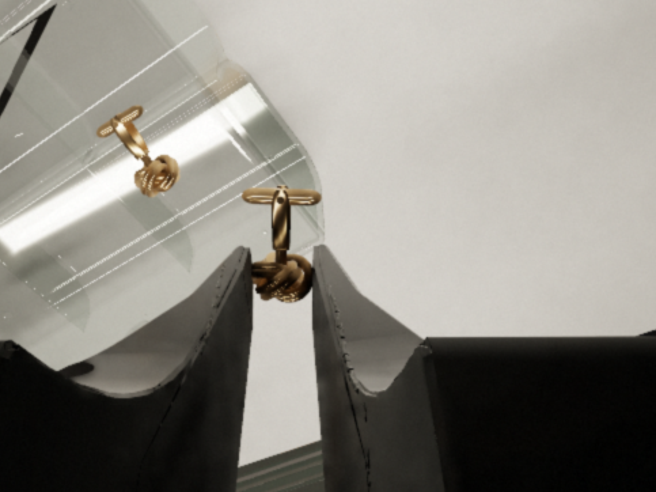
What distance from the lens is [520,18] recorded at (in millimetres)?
233

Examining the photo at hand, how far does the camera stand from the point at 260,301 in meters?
0.307

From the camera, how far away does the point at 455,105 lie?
252mm

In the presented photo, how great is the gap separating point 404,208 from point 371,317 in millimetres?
185

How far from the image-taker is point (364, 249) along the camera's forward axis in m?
0.291

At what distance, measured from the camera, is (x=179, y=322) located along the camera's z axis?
0.096 m

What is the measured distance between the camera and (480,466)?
3.1 centimetres

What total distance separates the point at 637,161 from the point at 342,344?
226 mm

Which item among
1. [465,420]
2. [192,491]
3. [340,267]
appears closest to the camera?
[465,420]

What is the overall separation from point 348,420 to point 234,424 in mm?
53

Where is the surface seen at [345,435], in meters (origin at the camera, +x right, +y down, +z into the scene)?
(0.002, 0.023, 0.079)

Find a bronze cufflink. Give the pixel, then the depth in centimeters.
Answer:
[275, 272], 14.5 centimeters

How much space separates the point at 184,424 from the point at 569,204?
23.8 centimetres

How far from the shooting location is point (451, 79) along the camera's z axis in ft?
0.805

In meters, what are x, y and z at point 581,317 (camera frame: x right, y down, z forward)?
(0.123, 0.034, 0.321)

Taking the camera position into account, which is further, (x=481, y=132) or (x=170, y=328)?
(x=481, y=132)

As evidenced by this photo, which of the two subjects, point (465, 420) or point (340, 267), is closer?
point (465, 420)

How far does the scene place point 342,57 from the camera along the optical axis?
23.8 centimetres
